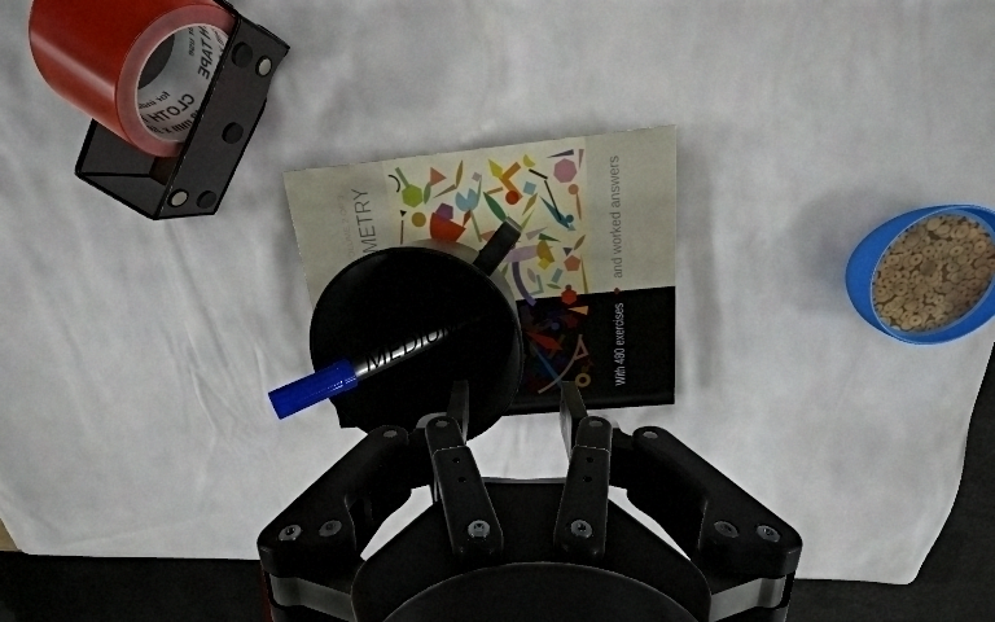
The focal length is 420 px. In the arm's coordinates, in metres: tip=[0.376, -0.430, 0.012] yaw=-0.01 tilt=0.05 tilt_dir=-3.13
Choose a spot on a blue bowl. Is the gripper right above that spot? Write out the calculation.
Blue bowl: at (921, 259)
Going straight down, the gripper lands at: (515, 337)
Error right in the image ≈ 0.288 m
Error up in the image ≈ 0.053 m
Image right, in the arm's axes = (cos(yaw), sin(yaw)) = (cos(-0.01), sin(-0.01)) = (1.000, -0.010)
Image up, in the arm's axes = (-sin(yaw), cos(yaw)) = (0.010, 1.000)
Move = error right × image right + error up × image up = 0.288 × (1.000, -0.010) + 0.053 × (0.010, 1.000) = (0.289, 0.050) m
Target = tip + move = (0.376, -0.430) + (0.289, 0.050) = (0.665, -0.380) m
Length of the move = √(0.289² + 0.050²) = 0.293 m
Lined up (within 0.02 m)? 0.293 ≥ 0.02, so no
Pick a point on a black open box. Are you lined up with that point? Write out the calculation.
Black open box: at (206, 153)
Going straight down, the gripper lands at: (515, 337)
Error right in the image ≈ -0.219 m
Error up in the image ≈ 0.123 m
Image right, in the arm's axes = (cos(yaw), sin(yaw)) = (cos(-0.01), sin(-0.01)) = (1.000, -0.010)
Image up, in the arm's axes = (-sin(yaw), cos(yaw)) = (0.010, 1.000)
Move = error right × image right + error up × image up = -0.219 × (1.000, -0.010) + 0.123 × (0.010, 1.000) = (-0.218, 0.125) m
Target = tip + move = (0.376, -0.430) + (-0.218, 0.125) = (0.158, -0.305) m
Length of the move = √((-0.218)² + 0.125²) = 0.251 m
Lined up (within 0.02 m)? 0.251 ≥ 0.02, so no
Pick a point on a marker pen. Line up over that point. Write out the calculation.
Marker pen: at (367, 367)
Going straight down, the gripper lands at: (515, 337)
Error right in the image ≈ -0.087 m
Error up in the image ≈ -0.004 m
Image right, in the arm's axes = (cos(yaw), sin(yaw)) = (cos(-0.01), sin(-0.01)) = (1.000, -0.010)
Image up, in the arm's axes = (-sin(yaw), cos(yaw)) = (0.010, 1.000)
Move = error right × image right + error up × image up = -0.087 × (1.000, -0.010) + (-0.004) × (0.010, 1.000) = (-0.087, -0.003) m
Target = tip + move = (0.376, -0.430) + (-0.087, -0.003) = (0.289, -0.433) m
Length of the move = √((-0.087)² + (-0.003)²) = 0.087 m
Lined up already (within 0.02 m)? 0.087 ≥ 0.02, so no
